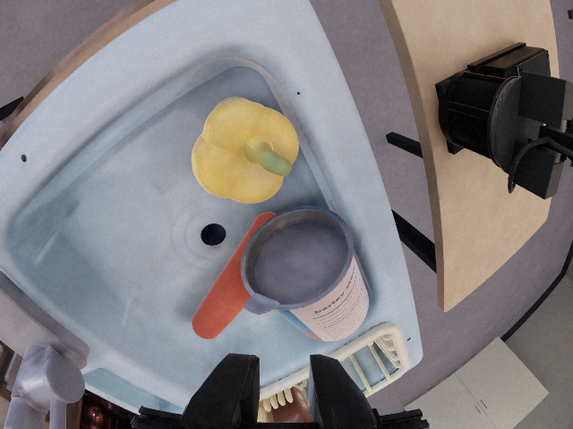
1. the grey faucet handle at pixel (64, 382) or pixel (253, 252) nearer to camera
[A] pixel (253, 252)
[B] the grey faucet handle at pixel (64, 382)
B
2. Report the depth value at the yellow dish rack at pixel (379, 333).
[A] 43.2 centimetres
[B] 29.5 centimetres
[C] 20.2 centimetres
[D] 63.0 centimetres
C
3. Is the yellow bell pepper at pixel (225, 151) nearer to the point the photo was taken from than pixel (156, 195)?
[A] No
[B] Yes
B
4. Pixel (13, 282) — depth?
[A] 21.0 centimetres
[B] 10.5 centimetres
B
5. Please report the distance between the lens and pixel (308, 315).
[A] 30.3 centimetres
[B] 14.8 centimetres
B
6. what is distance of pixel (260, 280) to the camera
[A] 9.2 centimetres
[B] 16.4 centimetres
B
